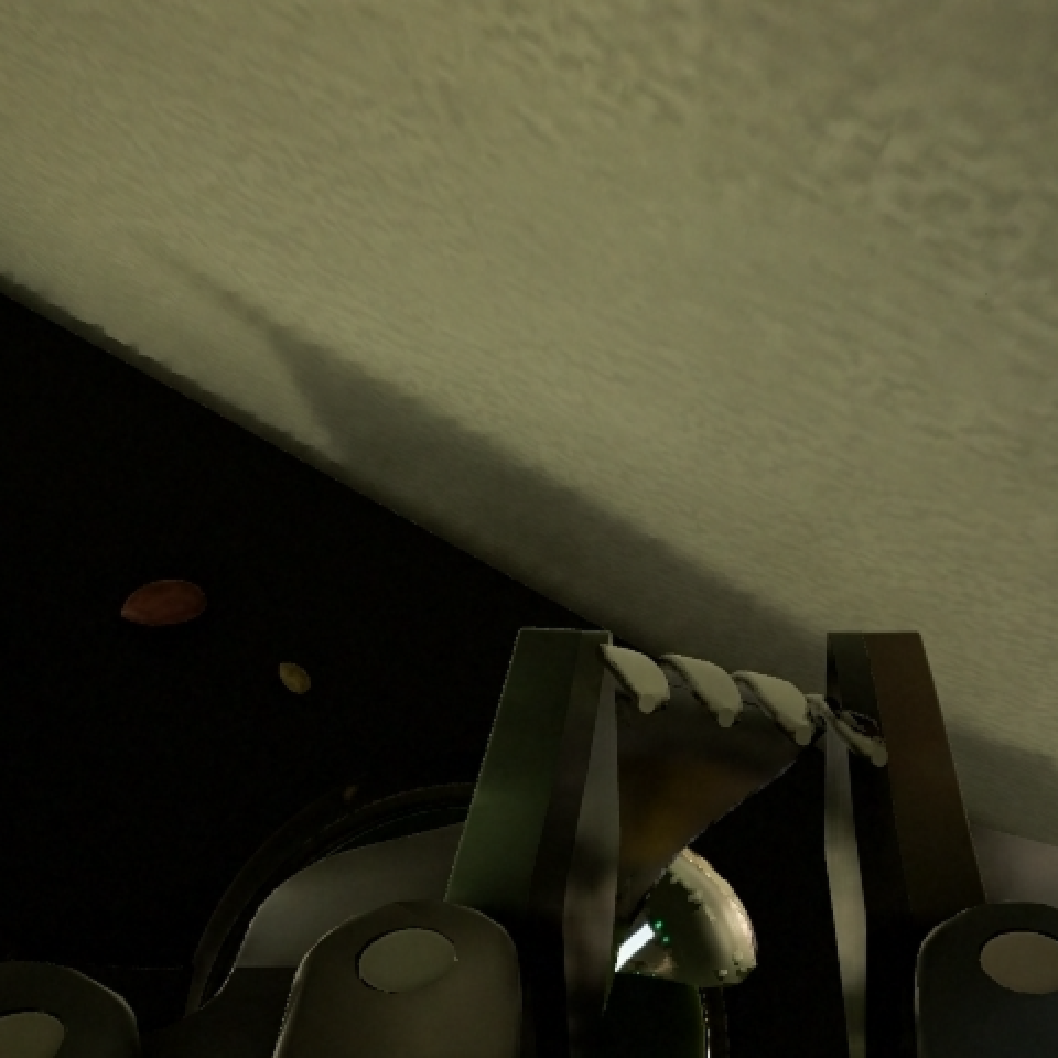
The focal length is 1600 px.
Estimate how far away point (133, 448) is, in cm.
38.4
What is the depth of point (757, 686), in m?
0.113
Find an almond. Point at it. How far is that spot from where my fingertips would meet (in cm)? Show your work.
Where the fingertips would meet: at (724, 737), depth ≈ 13.0 cm
Almond: at (181, 600), depth ≈ 37.1 cm
Forward = object depth - fingertip depth = 37.1 - 13.0 = 24.1 cm
Right of the fingertips ≈ -12.8 cm
Down from the fingertips ≈ 0.0 cm
Total distance = √(forward² + right² + down²) = √(24.1² + (-12.8)² + 0.0²) = 27.3 cm
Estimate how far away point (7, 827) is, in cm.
36.2
